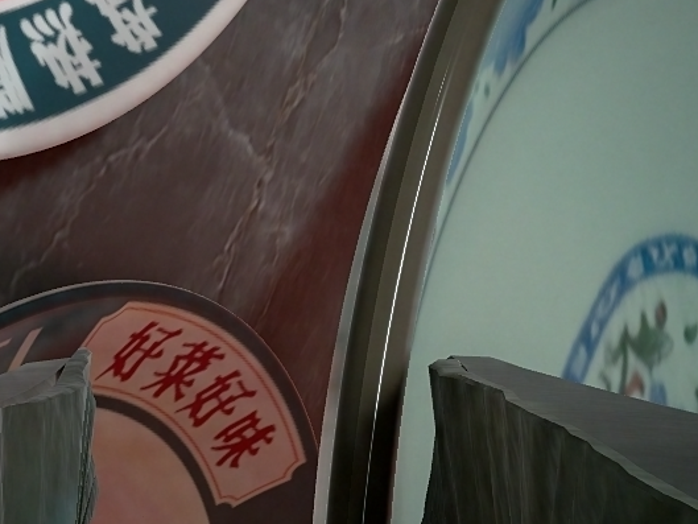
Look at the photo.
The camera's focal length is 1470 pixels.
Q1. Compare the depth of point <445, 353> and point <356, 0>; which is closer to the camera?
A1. point <445, 353>

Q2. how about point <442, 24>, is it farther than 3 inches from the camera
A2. Yes.

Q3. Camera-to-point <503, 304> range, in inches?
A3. 4.9

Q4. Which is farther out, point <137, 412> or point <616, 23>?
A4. point <137, 412>

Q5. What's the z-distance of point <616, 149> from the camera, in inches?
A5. 5.5

